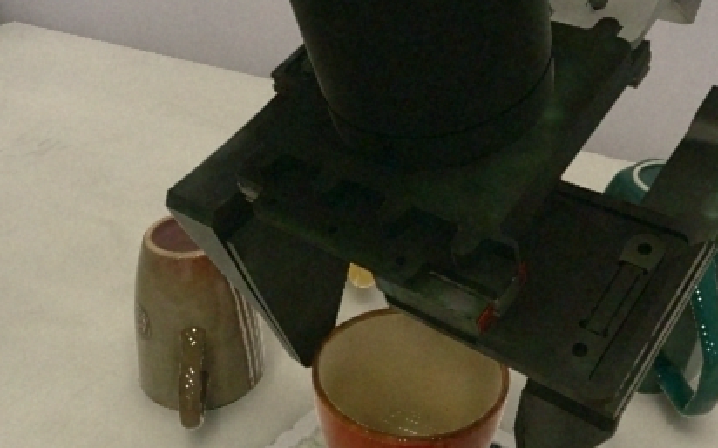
Query: Tell me how far into the scene the surface at 568,122 sits, measured from the camera. Reply in plain English.
Result: Estimated at 176 mm.
Query: Tell me how far into the scene the surface at 239,337 sits, measured from the camera. Reply in plain English.
Result: Estimated at 393 mm.
Query: Tell me how far into the scene the surface at 171,358 sits, measured from the camera. Reply in plain English.
Result: Estimated at 384 mm.
Query: Tell me how far into the scene the surface at 196,68 sits, measured from the camera. Reply in plain English.
Result: Estimated at 820 mm.
Query: Tell me how far into the scene the surface at 490,312 sits, measured from the camera. Reply in plain English.
Result: Estimated at 163 mm.
Query: Tell me how far into the scene the surface at 392,387 sits, measured from the camera. Reply in plain English.
Result: Estimated at 292 mm.
Query: depth of the surface at 584,281
Reply in plain English.
Result: Looks like 168 mm.
